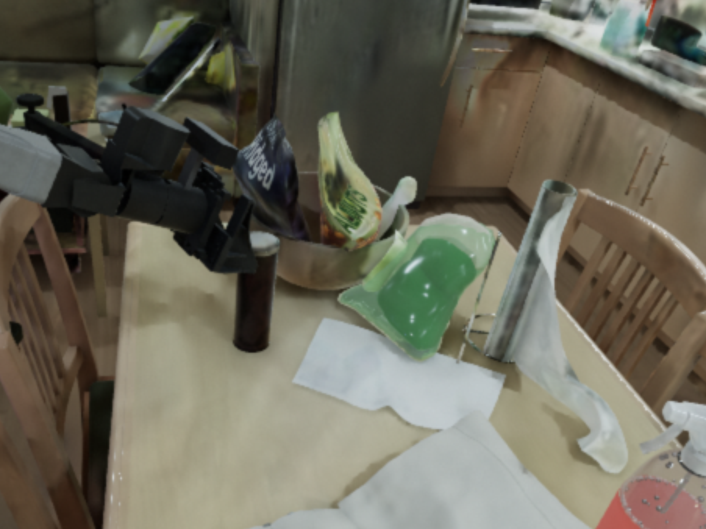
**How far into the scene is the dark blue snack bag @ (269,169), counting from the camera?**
93.3 cm

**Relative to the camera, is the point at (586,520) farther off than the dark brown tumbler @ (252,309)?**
no

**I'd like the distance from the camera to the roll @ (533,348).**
94.6 cm

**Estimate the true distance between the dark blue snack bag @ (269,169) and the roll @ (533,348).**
45.3 cm

